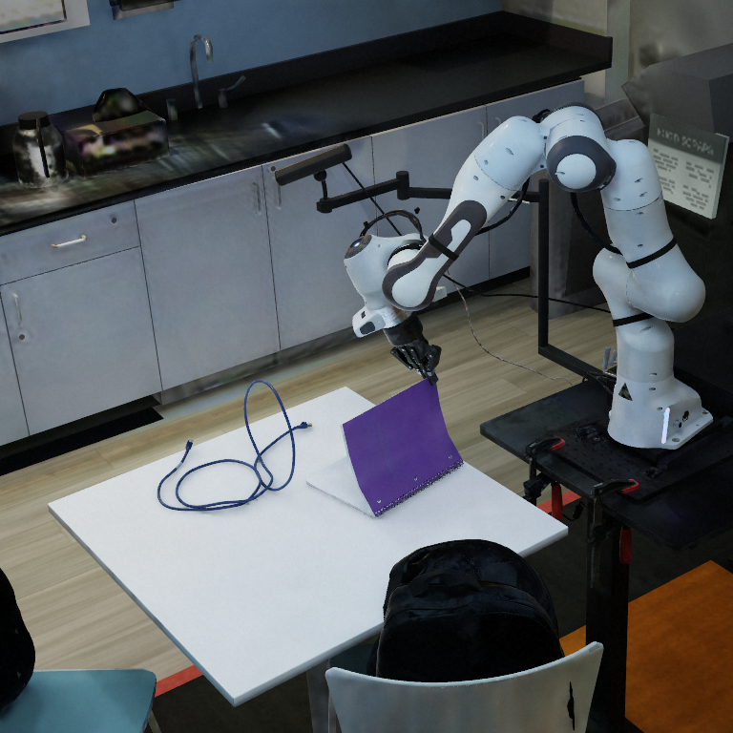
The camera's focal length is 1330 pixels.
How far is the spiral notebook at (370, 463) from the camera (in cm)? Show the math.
Actual span ≈ 29.6 cm
Edges: (322, 491), (444, 422)
Span in pixels = √((444 - 322)² + (491 - 422)²) = 140 px
Distance = focal length × actual span / span in pixels = 1330 × 29.6 / 140 = 281.2 cm
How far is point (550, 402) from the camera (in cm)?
296.1
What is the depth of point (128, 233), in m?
4.147
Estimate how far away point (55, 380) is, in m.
4.197
